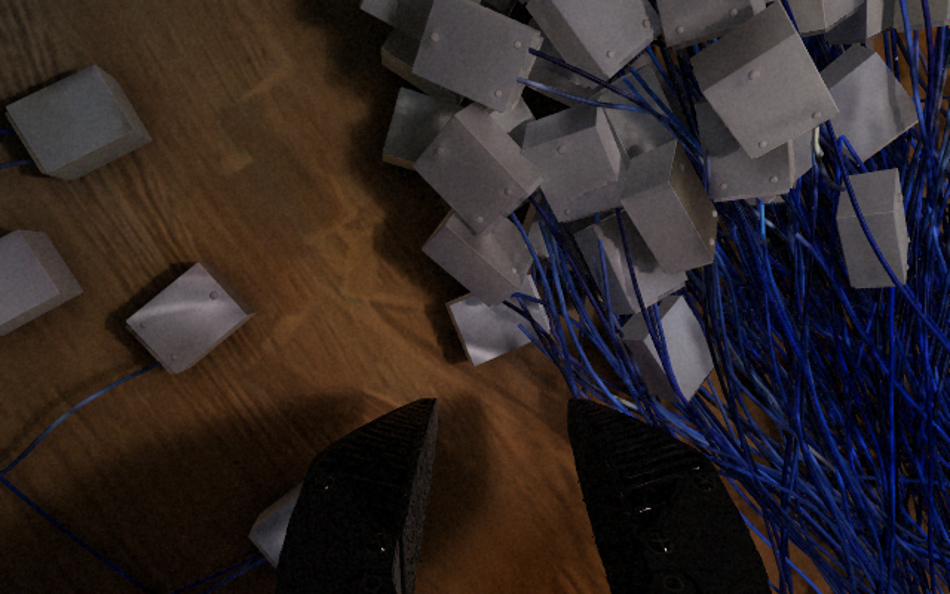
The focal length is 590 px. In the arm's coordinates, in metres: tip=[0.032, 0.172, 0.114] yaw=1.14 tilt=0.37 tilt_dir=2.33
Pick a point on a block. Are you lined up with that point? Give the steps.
Block: at (493, 173)
Going straight down, the gripper lands at: (482, 381)
Error right in the image ~ -0.005 m
Error up in the image ~ 0.074 m
Image right, in the arm's axes = (cos(yaw), sin(yaw)) = (cos(1.14), sin(1.14)) = (0.418, 0.909)
Image up, in the arm's axes = (-sin(yaw), cos(yaw)) = (-0.909, 0.418)
Move = error right * image right + error up * image up = -0.005 * (0.418, 0.909) + 0.074 * (-0.909, 0.418) = (-0.069, 0.026) m
New position = tip + move = (0.032, 0.172) + (-0.069, 0.026) = (-0.037, 0.198) m
Distance to move = sqrt((-0.069)**2 + 0.026**2) = 0.074 m
Lined up (within 0.02 m)? 0.074 >= 0.02, so no
